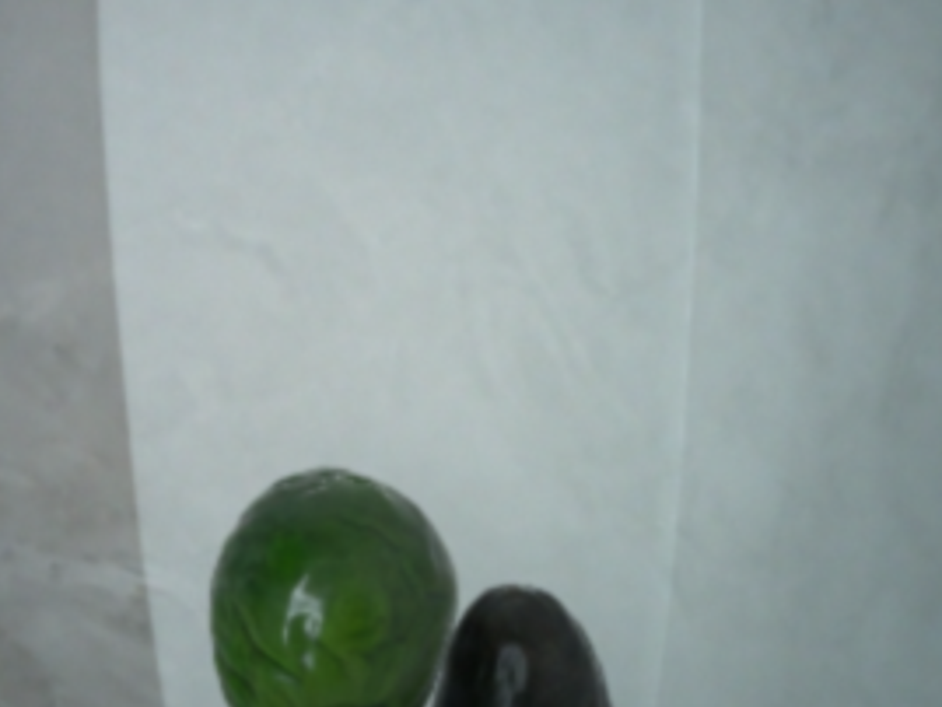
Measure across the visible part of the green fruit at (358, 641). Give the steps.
Real size ~ 5.6 cm
Endpoints: (214, 569), (437, 681)
Size in pixels = sqrt((437 - 214)**2 + (681 - 569)**2) = 250 px
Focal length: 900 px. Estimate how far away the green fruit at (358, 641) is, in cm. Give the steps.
Distance = focal length * real size / size in pixels = 900 * 5.6 / 250 = 20.2 cm
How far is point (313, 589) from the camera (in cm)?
18.8
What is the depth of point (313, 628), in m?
0.19
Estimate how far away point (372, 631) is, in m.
0.19
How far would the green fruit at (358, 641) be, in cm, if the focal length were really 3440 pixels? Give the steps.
Distance = focal length * real size / size in pixels = 3440 * 5.6 / 250 = 77.1 cm
